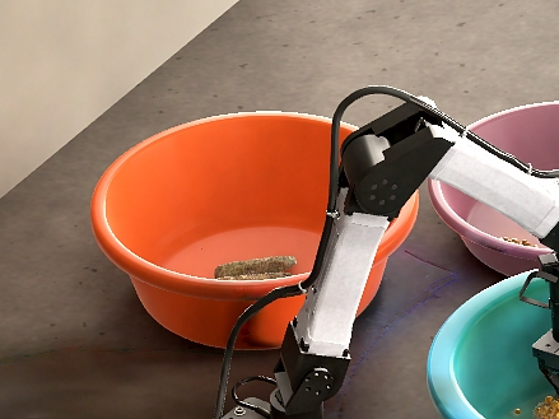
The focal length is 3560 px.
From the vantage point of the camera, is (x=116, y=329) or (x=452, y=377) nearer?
(x=452, y=377)

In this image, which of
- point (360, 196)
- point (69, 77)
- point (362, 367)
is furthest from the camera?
point (69, 77)

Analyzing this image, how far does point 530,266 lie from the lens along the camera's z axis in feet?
14.580

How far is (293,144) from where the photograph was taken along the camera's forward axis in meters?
4.599

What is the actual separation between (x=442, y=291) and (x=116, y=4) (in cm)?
67.9

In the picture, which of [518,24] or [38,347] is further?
[518,24]

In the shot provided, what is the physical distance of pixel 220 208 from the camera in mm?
4625

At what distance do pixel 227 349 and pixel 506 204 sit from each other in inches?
15.90

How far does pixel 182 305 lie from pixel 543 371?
1.511 feet

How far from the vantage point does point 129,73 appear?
4.922 metres

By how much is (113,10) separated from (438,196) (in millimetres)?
596

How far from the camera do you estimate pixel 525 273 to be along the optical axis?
4.252 meters

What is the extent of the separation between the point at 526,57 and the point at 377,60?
0.681 ft

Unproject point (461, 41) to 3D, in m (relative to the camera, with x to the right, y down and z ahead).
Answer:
(0.256, -0.236, 5.001)

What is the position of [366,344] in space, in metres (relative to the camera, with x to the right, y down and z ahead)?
(0.107, 0.167, 4.394)

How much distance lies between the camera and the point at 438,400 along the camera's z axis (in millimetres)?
4049

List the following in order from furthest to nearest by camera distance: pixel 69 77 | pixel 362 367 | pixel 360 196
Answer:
pixel 69 77, pixel 362 367, pixel 360 196

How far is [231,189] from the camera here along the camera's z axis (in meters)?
4.621

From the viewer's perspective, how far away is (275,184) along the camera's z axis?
4.621 meters

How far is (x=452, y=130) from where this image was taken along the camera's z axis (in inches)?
157.76

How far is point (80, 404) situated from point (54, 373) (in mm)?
75

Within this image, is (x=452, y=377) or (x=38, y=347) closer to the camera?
(x=452, y=377)

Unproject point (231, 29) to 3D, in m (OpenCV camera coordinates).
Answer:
(-0.069, -0.255, 5.062)
